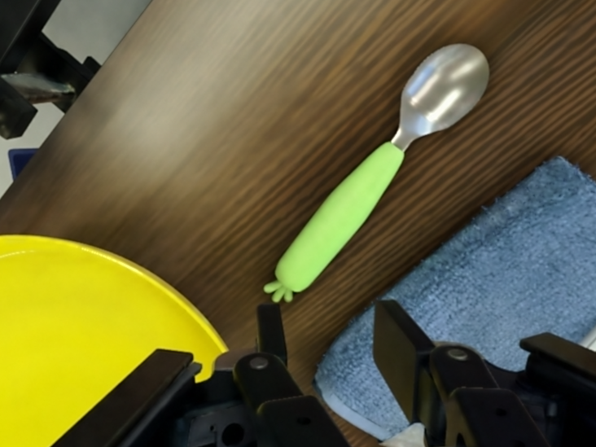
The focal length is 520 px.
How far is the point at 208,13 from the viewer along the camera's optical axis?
0.25 m

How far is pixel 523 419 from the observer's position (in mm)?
94

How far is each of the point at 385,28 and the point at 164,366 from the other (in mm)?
196

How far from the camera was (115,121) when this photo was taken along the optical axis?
0.27m

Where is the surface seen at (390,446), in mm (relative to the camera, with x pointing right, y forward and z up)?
(51, 290, -125)

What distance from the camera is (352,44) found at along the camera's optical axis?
0.25m

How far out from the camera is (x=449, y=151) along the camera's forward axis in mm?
260

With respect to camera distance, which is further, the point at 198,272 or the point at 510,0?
the point at 198,272

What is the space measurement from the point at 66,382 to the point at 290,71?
0.596 feet

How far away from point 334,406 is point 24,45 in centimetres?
23.5

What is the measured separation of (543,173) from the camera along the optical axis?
243mm

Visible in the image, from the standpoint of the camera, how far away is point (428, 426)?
12.9 cm

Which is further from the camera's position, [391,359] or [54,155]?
[54,155]

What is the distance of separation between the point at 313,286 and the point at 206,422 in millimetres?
179

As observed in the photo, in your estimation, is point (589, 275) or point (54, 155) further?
point (54, 155)

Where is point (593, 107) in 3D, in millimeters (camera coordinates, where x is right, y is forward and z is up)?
(134, 250, 52)

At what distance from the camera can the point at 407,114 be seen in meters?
0.25
